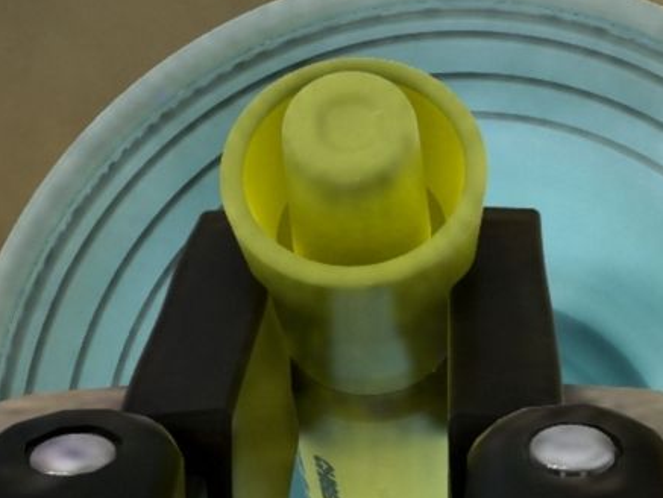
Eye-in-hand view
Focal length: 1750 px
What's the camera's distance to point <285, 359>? roughly 13.7 centimetres
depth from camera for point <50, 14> roughly 29.7 centimetres
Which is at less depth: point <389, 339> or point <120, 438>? point <120, 438>
